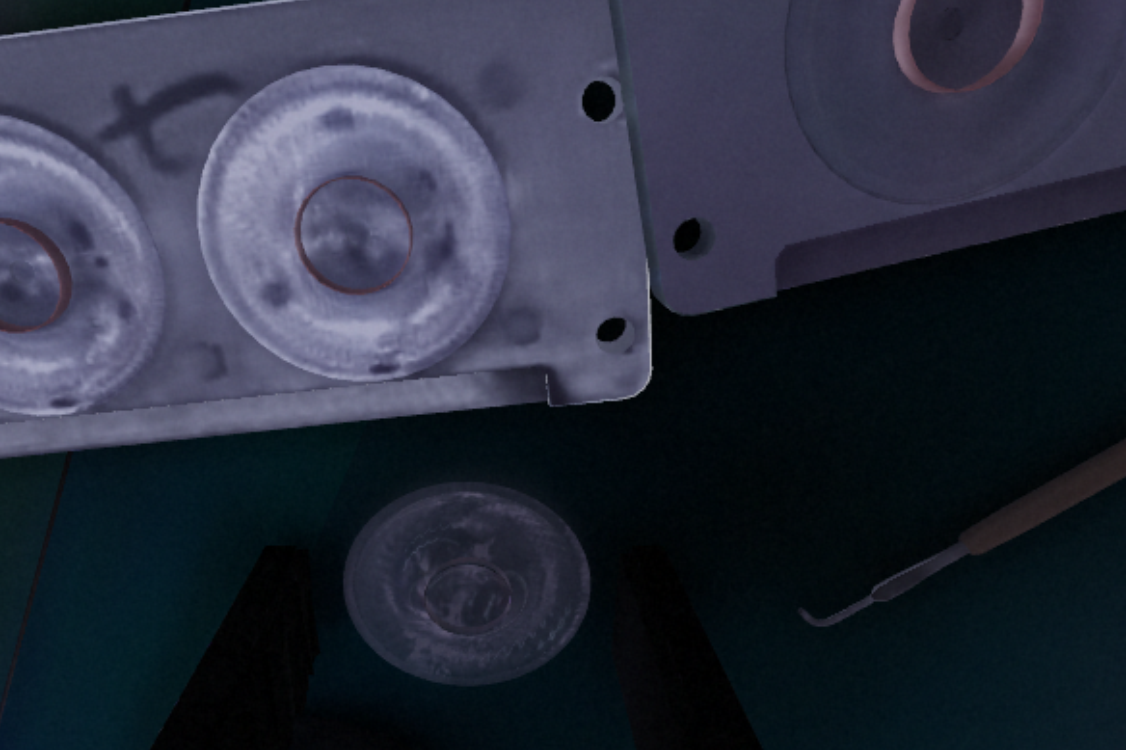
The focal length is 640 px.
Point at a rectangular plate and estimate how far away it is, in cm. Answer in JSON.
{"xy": [348, 270], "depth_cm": 11.7}
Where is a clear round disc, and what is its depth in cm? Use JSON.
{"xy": [434, 608], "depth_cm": 14.6}
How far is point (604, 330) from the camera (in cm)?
12.8
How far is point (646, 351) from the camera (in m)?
0.12
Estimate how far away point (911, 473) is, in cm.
13.8
